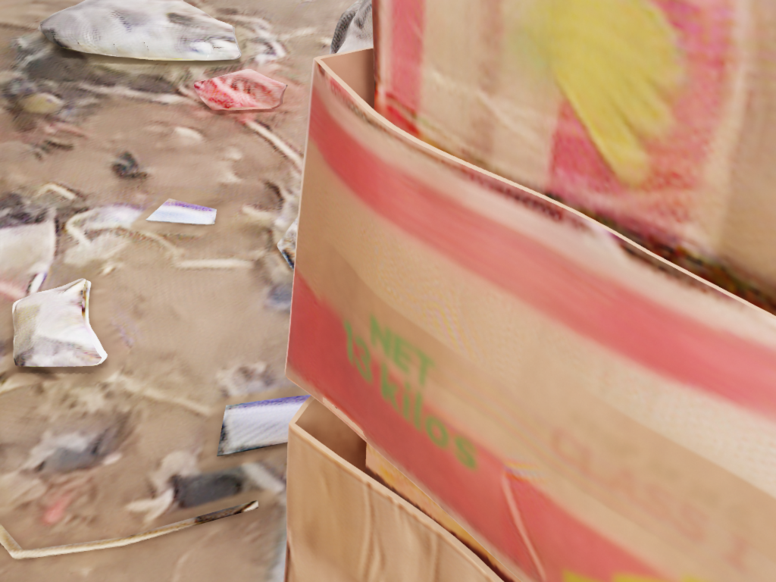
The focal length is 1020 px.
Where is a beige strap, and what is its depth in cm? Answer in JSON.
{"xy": [201, 519], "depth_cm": 104.8}
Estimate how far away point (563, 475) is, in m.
0.572
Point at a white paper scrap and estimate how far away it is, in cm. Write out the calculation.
Pixel: (176, 208)
Edges: (156, 209), (215, 213)
Span in pixels = √((215 − 156)² + (213 − 209)²) = 59 px
Actual span ≈ 9.0 cm
Depth = focal length × actual span ÷ span in pixels = 1020 × 9.0 ÷ 59 = 155.6 cm
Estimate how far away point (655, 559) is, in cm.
55.3
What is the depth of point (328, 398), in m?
0.782
